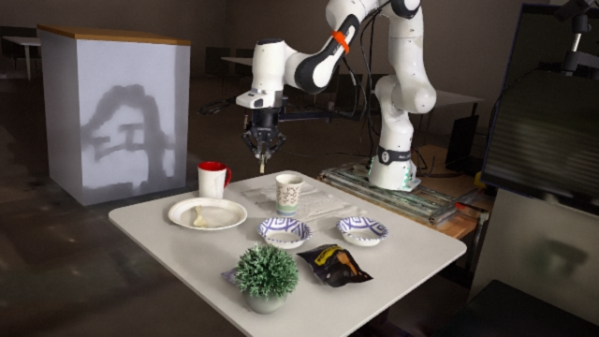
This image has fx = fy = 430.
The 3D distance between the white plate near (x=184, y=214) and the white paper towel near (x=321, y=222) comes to 0.4 meters.
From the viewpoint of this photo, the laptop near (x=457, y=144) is 2.1 meters away.
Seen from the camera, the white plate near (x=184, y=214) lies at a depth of 1.3 meters.
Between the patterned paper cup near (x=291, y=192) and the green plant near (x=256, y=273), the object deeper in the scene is the patterned paper cup.
